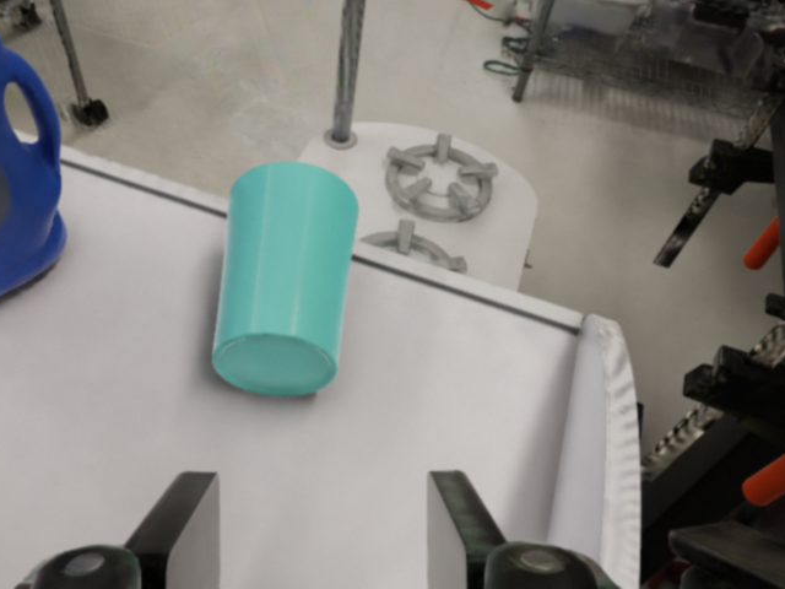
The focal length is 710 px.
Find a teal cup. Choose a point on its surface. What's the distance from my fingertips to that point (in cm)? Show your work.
Where the fingertips would meet: at (320, 524), depth ≈ 12.8 cm
Teal cup: at (296, 331), depth ≈ 21.1 cm
Forward = object depth - fingertip depth = 21.1 - 12.8 = 8.3 cm
Right of the fingertips ≈ -0.9 cm
Down from the fingertips ≈ -2.3 cm
Straight-line distance = sqrt(forward^2 + right^2 + down^2) = sqrt(8.3^2 + (-0.9)^2 + (-2.3)^2) = 8.7 cm
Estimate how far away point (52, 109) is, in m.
0.241
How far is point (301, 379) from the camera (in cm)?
23.2
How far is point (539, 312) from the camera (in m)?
0.271
